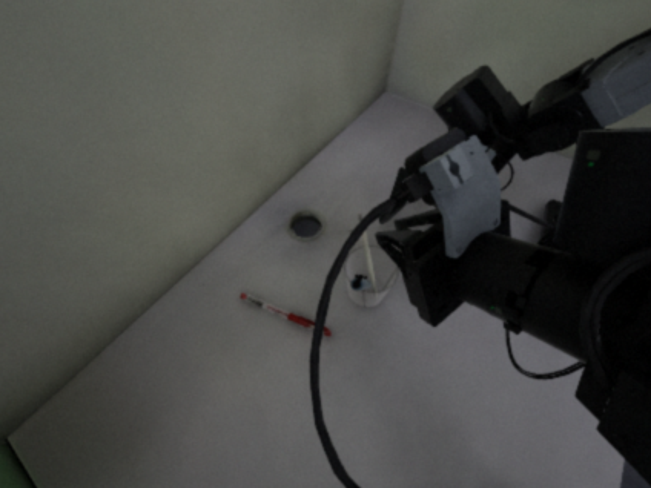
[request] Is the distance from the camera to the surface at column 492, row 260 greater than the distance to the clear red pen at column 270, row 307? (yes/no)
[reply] No.
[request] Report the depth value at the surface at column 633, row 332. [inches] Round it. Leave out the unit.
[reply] 5
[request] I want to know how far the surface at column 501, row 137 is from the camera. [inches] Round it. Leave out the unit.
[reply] 14
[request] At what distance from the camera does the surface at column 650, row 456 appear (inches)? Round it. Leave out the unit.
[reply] 4
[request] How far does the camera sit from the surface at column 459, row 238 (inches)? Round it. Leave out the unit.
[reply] 8
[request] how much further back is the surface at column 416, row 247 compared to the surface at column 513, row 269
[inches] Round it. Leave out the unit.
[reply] 2
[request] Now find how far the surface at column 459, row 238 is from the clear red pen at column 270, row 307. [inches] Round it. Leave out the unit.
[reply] 12
